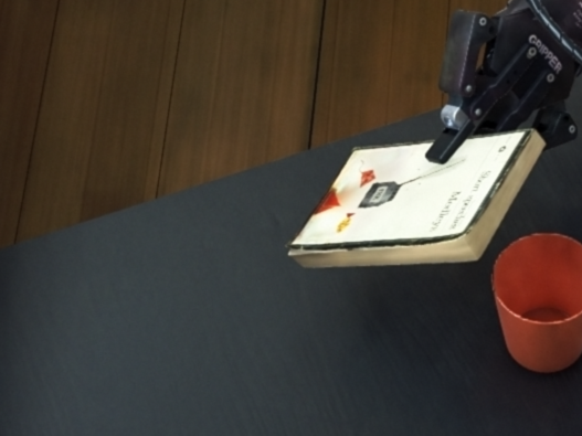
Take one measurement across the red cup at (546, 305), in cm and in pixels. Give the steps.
Physical span ≈ 10.0 cm
Edge pixels: (546, 232), (546, 371)
Span in pixels = 371 - 232 = 139 px
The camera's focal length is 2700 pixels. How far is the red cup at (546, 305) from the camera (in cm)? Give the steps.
Depth = focal length · physical span / span in pixels = 2700 · 10.0 / 139 = 194.2 cm
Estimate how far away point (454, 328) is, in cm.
196.1
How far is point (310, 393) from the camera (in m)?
1.931
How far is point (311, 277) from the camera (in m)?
1.991
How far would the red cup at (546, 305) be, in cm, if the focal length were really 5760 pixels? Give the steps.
Depth = focal length · physical span / span in pixels = 5760 · 10.0 / 139 = 414.4 cm
